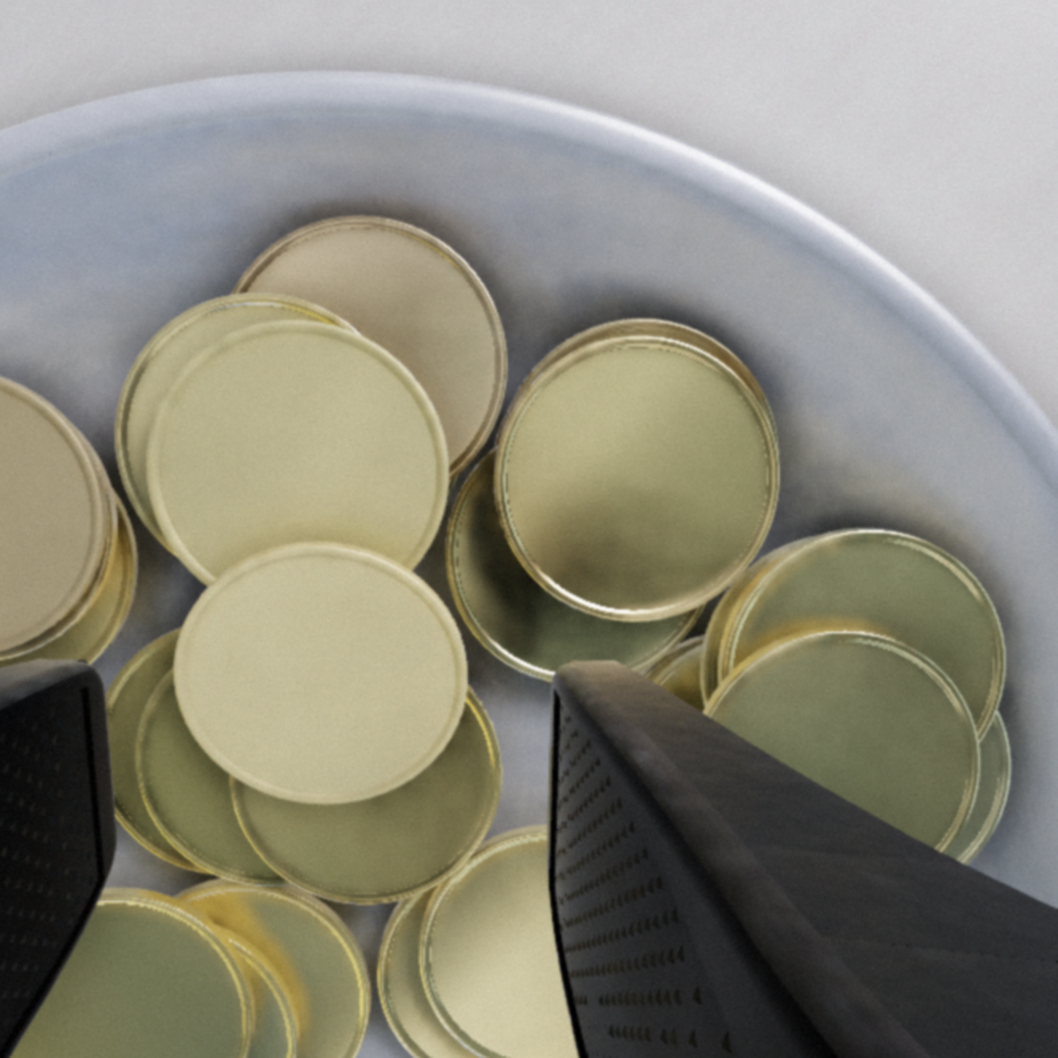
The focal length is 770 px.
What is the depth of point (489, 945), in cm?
9.9
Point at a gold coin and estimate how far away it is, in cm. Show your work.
Location: (312, 673)
Edges: (173, 672), (467, 672)
Span in the image = 467 - 173 = 294 px
Actual span ~ 3.4 cm
Distance from the camera = focal length * actual span / span in the image = 770 * 3.4 / 294 = 8.9 cm
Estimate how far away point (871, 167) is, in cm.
9.8
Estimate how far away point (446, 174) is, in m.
0.085
